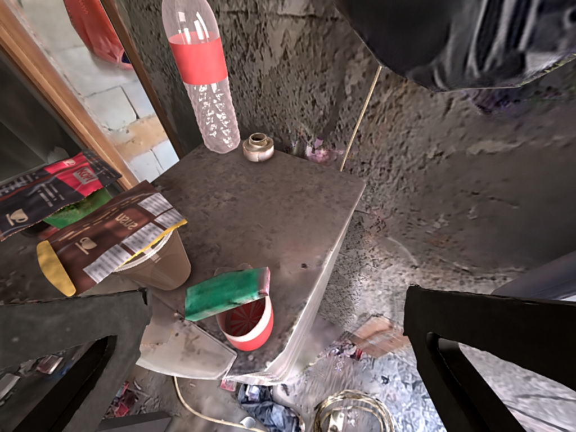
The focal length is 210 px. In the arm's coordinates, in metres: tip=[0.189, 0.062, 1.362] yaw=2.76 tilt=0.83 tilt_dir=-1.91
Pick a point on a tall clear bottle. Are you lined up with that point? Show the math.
Tall clear bottle: pixel (213, 116)
Where the gripper would land if lowered straight down: (297, 387)
Gap right in the image ≈ -0.114 m
Gap up in the image ≈ 0.306 m
Image right, in the arm's axes = (cos(yaw), sin(yaw)) = (cos(2.76), sin(2.76)) = (-0.928, 0.372)
Image up, in the arm's axes = (-sin(yaw), cos(yaw)) = (-0.372, -0.928)
Move = gap right · image right + gap up · image up = -0.114 · (-0.928, 0.372) + 0.306 · (-0.372, -0.928) = (-0.008, -0.326) m
New position = tip + move = (0.189, 0.062) + (-0.008, -0.326) = (0.181, -0.264) m
Distance to move = √((-0.008)² + (-0.326)²) = 0.326 m
Lined up (within 0.02 m)? 0.326 ≥ 0.02, so no
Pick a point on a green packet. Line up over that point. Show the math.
Green packet: pixel (228, 291)
Where the gripper would land if lowered straight down: (297, 387)
Gap right in the image ≈ -0.036 m
Gap up in the image ≈ 0.029 m
Image right, in the arm's axes = (cos(yaw), sin(yaw)) = (cos(2.76), sin(2.76)) = (-0.928, 0.372)
Image up, in the arm's axes = (-sin(yaw), cos(yaw)) = (-0.372, -0.928)
Move = gap right · image right + gap up · image up = -0.036 · (-0.928, 0.372) + 0.029 · (-0.372, -0.928) = (0.023, -0.040) m
New position = tip + move = (0.189, 0.062) + (0.023, -0.040) = (0.212, 0.022) m
Distance to move = √(0.023² + (-0.040)²) = 0.046 m
Lined up before moving (within 0.02 m)? 0.046 ≥ 0.02, so no
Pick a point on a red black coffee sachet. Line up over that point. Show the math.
Red black coffee sachet: pixel (59, 177)
Where the gripper would land if lowered straight down: (297, 387)
Gap right in the image ≈ -0.234 m
Gap up in the image ≈ 0.150 m
Image right, in the arm's axes = (cos(yaw), sin(yaw)) = (cos(2.76), sin(2.76)) = (-0.928, 0.372)
Image up, in the arm's axes = (-sin(yaw), cos(yaw)) = (-0.372, -0.928)
Move = gap right · image right + gap up · image up = -0.234 · (-0.928, 0.372) + 0.150 · (-0.372, -0.928) = (0.161, -0.226) m
New position = tip + move = (0.189, 0.062) + (0.161, -0.226) = (0.350, -0.164) m
Distance to move = √(0.161² + (-0.226)²) = 0.277 m
Lined up before moving (within 0.02 m)? 0.277 ≥ 0.02, so no
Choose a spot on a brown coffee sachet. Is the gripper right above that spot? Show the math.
Brown coffee sachet: pixel (136, 212)
Where the gripper would land if lowered straight down: (297, 387)
Gap right in the image ≈ -0.126 m
Gap up in the image ≈ 0.097 m
Image right, in the arm's axes = (cos(yaw), sin(yaw)) = (cos(2.76), sin(2.76)) = (-0.928, 0.372)
Image up, in the arm's axes = (-sin(yaw), cos(yaw)) = (-0.372, -0.928)
Move = gap right · image right + gap up · image up = -0.126 · (-0.928, 0.372) + 0.097 · (-0.372, -0.928) = (0.081, -0.137) m
New position = tip + move = (0.189, 0.062) + (0.081, -0.137) = (0.270, -0.075) m
Distance to move = √(0.081² + (-0.137)²) = 0.159 m
Lined up (within 0.02 m)? 0.159 ≥ 0.02, so no
